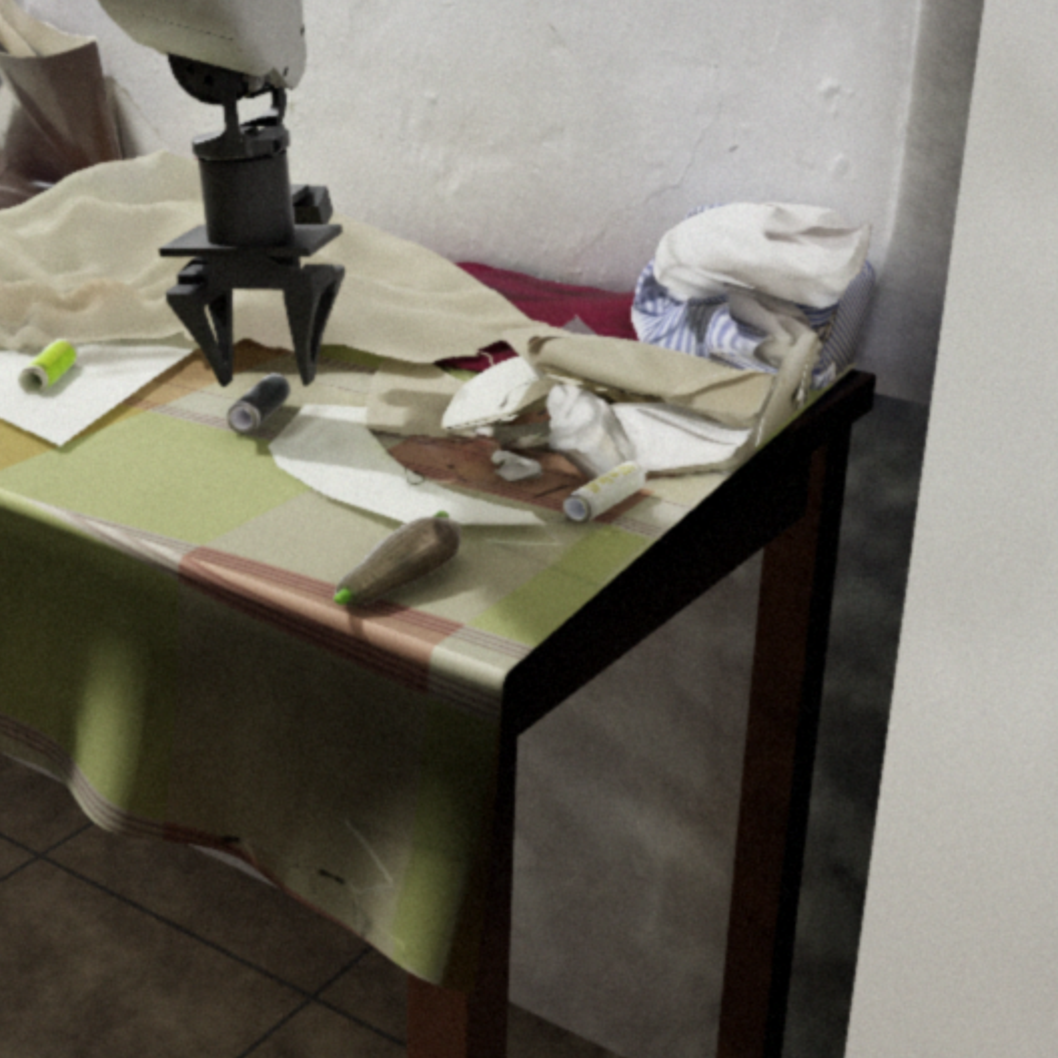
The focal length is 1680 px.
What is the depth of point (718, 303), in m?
1.210
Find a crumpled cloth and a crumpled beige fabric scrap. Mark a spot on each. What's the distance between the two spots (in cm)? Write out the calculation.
Crumpled cloth: pixel (764, 273), depth ≈ 115.5 cm
Crumpled beige fabric scrap: pixel (658, 365), depth ≈ 115.3 cm
Offset across the image ≈ 9.7 cm
Depth offset = 115.5 − 115.3 = 0.2 cm
Distance = √(offset across the image² + depth offset²) = √(9.7² + 0.2²) = 9.7 cm
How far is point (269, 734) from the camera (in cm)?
93.3
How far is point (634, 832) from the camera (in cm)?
153.7
